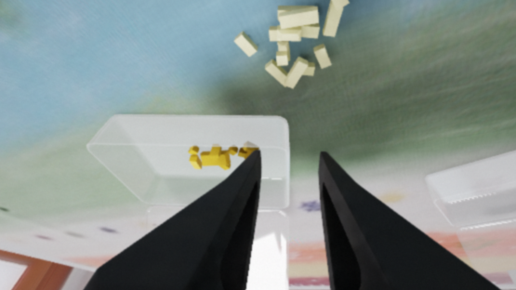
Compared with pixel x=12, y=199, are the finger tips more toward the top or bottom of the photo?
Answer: Top.
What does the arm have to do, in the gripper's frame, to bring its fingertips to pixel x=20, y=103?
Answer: 13.8cm to the left; 2.4cm up; 0.9cm forward.
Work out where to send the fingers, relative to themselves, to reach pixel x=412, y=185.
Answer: 8.5cm to the right; 4.3cm down; 2.7cm forward.
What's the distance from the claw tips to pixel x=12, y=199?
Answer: 26.9cm.
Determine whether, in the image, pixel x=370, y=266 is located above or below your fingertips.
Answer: Below.
